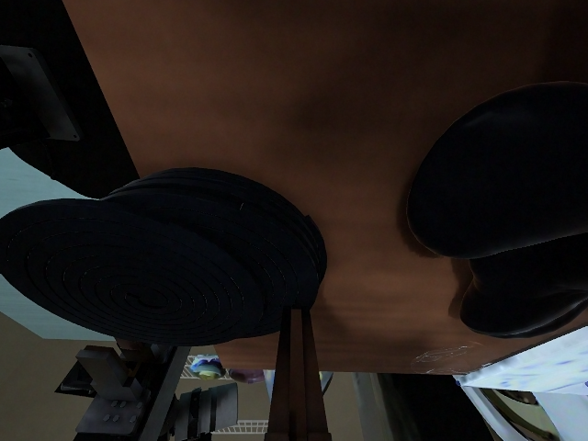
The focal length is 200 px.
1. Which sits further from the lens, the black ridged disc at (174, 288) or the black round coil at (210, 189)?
The black ridged disc.
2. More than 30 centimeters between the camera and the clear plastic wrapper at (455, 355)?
No.
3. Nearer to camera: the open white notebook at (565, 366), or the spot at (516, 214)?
The spot at (516, 214).
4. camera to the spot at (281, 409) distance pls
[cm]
6.1 centimeters.
